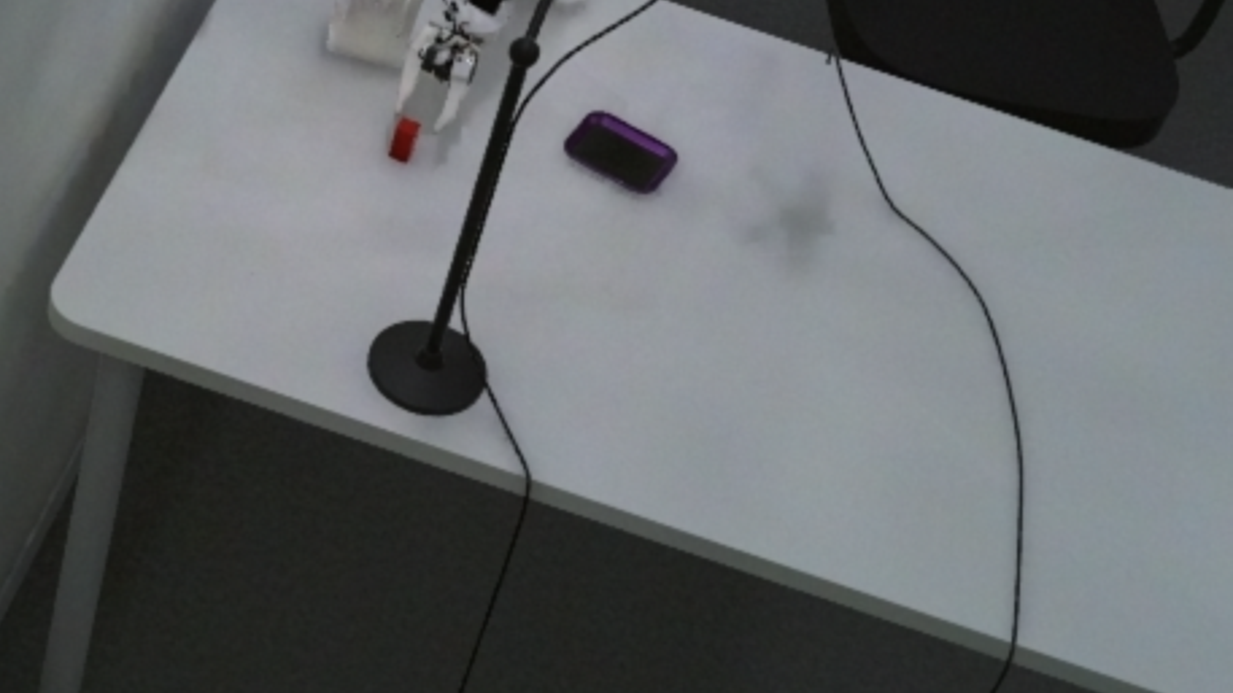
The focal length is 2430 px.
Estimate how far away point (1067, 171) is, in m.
2.665
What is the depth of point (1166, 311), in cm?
252.1
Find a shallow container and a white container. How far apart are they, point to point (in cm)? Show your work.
Shallow container: pixel (611, 141), depth ≈ 251.5 cm
White container: pixel (379, 25), depth ≈ 248.9 cm
Gap across the image ≈ 26.7 cm
Depth gap = 251.5 - 248.9 = 2.6 cm
Distance = √(gap across the image² + depth gap²) = √(26.7² + 2.6²) = 26.8 cm
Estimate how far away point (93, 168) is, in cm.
243.0
